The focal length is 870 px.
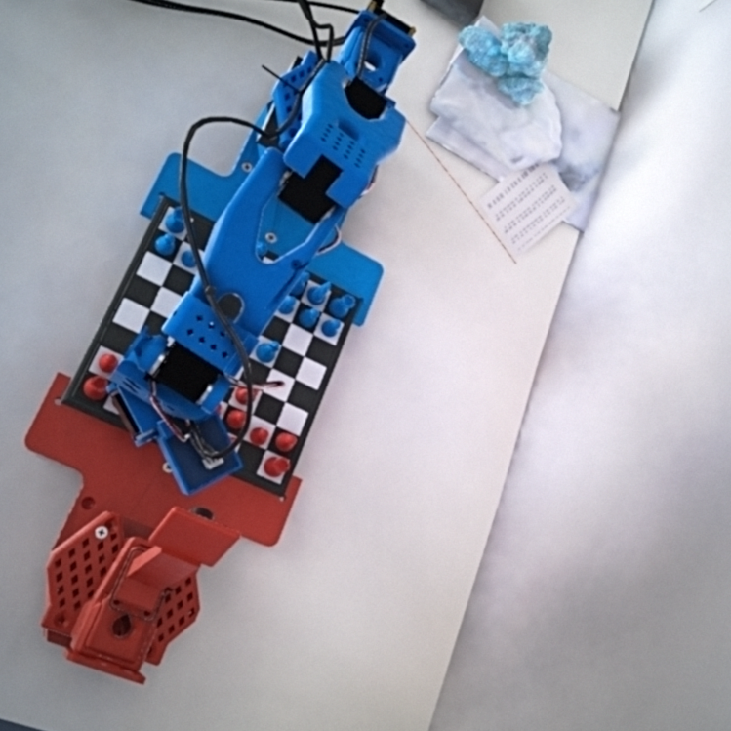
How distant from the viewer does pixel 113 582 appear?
57.3 cm

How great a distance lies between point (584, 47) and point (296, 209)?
0.564 meters

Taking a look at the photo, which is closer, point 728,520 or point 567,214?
point 728,520

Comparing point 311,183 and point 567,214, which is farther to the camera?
point 567,214

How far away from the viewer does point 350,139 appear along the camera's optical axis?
54.0 cm

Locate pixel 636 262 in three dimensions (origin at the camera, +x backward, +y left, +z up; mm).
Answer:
(-785, -247, 94)

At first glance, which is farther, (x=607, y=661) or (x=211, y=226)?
(x=211, y=226)

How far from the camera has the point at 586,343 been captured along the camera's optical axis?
2.630 feet

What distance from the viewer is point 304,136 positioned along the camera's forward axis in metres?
0.508

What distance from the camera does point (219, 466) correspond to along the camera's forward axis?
60.6 cm

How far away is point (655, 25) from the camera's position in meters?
0.982

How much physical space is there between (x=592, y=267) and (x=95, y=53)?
49.1 cm

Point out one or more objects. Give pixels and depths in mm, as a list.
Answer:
- white bag (467, 86): 825 mm

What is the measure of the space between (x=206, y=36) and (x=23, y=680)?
55.0 cm

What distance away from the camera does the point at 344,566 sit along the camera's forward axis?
29.24 inches

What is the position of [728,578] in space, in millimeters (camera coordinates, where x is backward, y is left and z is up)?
(-519, -221, -130)

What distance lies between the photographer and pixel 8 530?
2.130ft

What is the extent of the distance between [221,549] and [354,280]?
1.169ft
